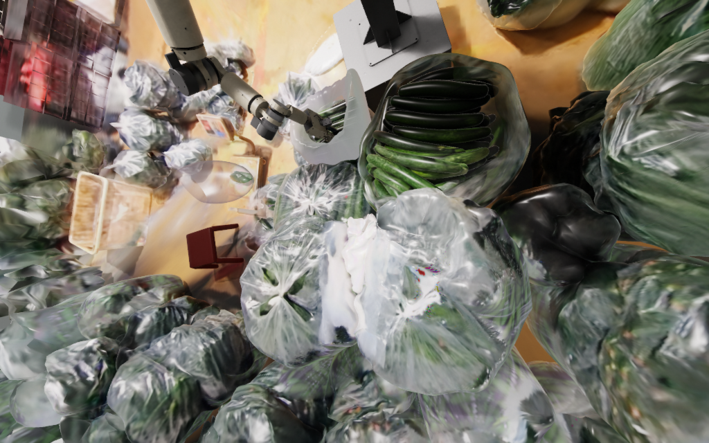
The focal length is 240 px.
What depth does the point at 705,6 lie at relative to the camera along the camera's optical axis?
70.8 centimetres

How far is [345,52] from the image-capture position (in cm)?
126.6

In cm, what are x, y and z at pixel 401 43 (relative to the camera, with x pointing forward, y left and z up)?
(114.3, -23.0, 86.0)

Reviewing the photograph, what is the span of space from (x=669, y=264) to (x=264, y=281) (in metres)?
1.113

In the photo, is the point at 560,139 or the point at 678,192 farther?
the point at 560,139

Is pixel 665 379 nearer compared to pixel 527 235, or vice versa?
pixel 665 379

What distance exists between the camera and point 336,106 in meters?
1.115

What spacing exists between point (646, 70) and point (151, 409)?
205.7cm

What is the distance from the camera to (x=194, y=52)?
670 mm

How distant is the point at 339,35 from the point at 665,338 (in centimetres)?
164.7

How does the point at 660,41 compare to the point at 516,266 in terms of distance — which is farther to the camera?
the point at 660,41

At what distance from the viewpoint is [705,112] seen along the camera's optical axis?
0.427 m

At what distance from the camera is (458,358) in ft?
1.823

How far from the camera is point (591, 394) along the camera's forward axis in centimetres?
67.3

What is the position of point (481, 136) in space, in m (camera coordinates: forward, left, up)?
(0.641, -0.345, 0.230)

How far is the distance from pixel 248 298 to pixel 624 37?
5.472 feet

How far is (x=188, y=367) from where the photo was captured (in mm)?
1223
